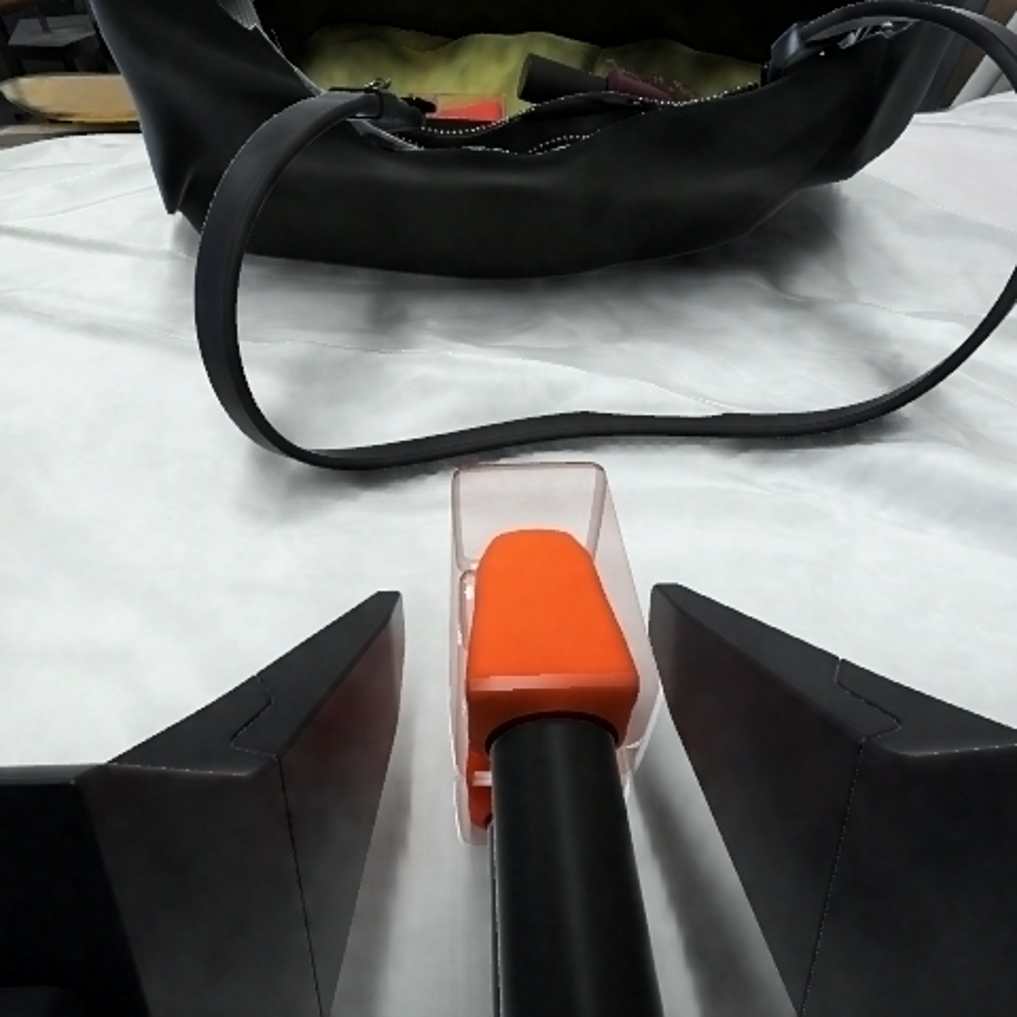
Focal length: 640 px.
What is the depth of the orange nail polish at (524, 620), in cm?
8.6
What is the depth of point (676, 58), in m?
0.305
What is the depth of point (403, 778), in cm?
12.2
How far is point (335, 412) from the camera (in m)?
0.212
